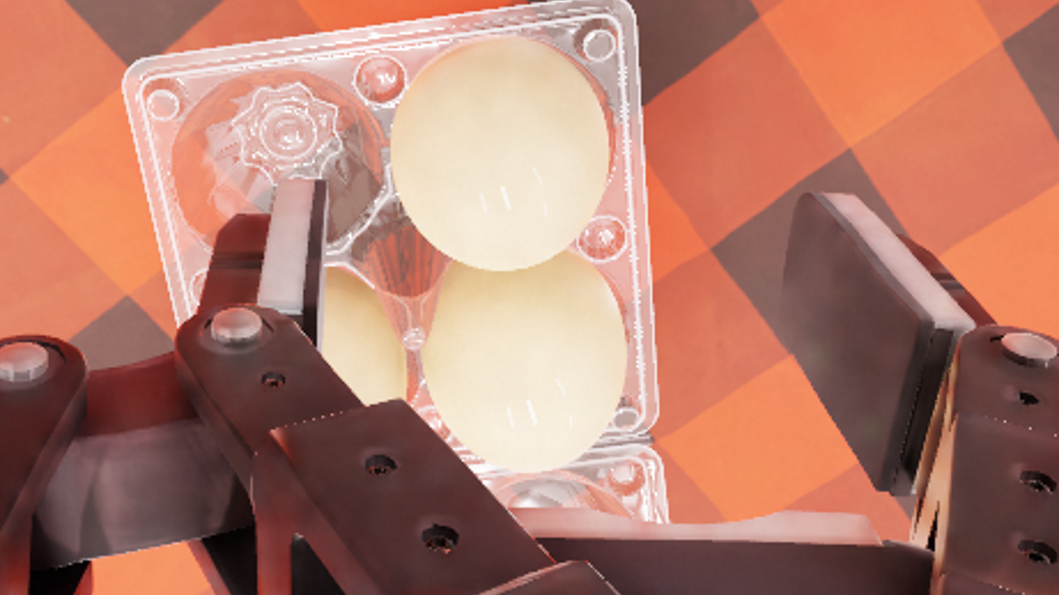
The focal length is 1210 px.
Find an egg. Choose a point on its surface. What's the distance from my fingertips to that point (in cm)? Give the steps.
Where the fingertips would meet: at (547, 239), depth ≈ 17.1 cm
Egg: at (504, 189), depth ≈ 22.0 cm
Ahead = object depth - fingertip depth = 22.0 - 17.1 = 4.9 cm
Right of the fingertips ≈ -0.1 cm
Down from the fingertips ≈ -0.7 cm
Total distance = √(ahead² + right² + down²) = √(4.9² + (-0.1)² + (-0.7)²) = 5.0 cm
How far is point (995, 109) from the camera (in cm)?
28.7
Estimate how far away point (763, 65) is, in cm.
28.2
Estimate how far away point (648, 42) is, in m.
0.279
